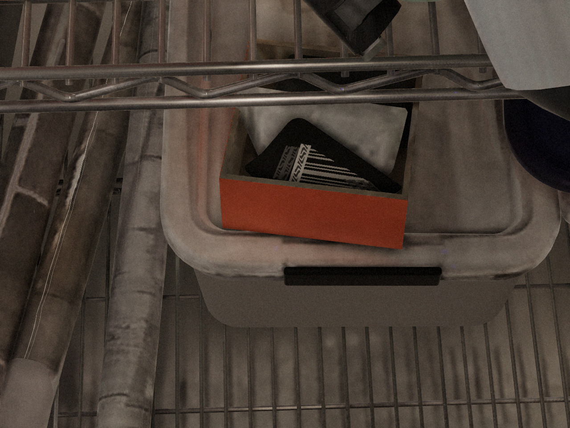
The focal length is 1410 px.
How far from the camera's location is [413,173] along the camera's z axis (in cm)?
106.4

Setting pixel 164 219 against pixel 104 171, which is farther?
pixel 104 171

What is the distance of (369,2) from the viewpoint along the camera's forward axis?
0.460 meters

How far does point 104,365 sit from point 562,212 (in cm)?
38.3

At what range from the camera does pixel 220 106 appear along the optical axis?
632 mm

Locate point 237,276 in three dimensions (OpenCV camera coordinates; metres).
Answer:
(-0.035, 0.046, 1.029)

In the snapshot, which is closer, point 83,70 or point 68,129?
point 83,70

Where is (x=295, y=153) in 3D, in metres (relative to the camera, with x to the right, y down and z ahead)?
(0.007, -0.043, 0.995)

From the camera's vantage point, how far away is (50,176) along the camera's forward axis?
1.205 meters

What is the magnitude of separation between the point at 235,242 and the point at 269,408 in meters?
0.196

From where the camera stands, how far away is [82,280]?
1181 mm

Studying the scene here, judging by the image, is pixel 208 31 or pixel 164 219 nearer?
pixel 208 31

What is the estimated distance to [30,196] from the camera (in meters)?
1.187

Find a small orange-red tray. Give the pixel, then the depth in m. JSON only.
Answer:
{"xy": [288, 203], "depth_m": 0.989}

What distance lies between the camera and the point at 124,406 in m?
1.112

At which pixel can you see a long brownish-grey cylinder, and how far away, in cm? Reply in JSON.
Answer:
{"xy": [36, 359], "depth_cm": 113.7}

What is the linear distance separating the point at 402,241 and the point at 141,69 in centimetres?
43.5

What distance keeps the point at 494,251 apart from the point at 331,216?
12.5cm

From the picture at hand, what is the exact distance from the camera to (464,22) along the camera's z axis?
1.127 meters
